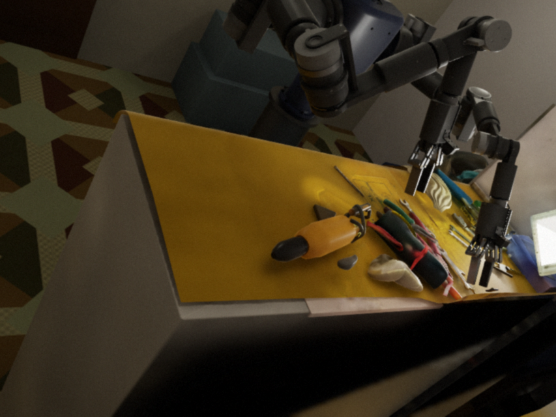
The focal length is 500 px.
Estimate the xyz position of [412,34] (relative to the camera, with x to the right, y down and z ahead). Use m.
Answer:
(0.454, -0.586, 1.668)

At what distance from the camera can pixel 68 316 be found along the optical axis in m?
1.195

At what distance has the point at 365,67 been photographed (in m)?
1.485

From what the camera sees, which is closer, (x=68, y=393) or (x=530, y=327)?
(x=68, y=393)

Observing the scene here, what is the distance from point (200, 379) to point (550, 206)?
1242 millimetres

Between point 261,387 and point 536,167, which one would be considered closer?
point 261,387

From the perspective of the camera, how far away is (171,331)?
78.2 cm

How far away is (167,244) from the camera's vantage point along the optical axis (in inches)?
32.88

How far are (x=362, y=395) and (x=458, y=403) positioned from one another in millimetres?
1355

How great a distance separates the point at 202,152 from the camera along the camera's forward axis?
1.062 m

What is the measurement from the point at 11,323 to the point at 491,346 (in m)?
1.916

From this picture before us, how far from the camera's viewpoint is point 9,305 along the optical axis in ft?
7.220

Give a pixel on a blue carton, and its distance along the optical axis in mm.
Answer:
(526, 268), 1484 mm

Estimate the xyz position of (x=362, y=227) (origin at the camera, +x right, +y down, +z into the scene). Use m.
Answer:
(0.179, 0.040, 1.059)

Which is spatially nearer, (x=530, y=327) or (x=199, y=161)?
(x=199, y=161)

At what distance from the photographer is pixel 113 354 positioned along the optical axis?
0.956m

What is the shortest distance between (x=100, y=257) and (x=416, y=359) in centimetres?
95.9

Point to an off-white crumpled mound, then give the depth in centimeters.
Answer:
[395, 269], 106.7 centimeters

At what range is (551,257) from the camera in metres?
1.448
